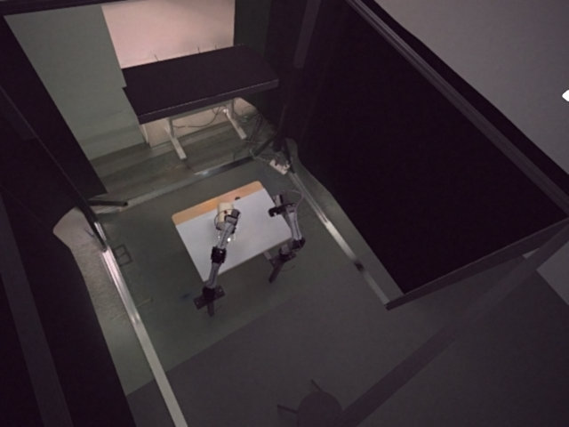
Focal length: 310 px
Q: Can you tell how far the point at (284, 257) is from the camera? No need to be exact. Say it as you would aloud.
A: eight feet
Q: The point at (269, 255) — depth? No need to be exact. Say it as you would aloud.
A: ten feet
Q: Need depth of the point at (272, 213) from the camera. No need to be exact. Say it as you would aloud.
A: seven feet
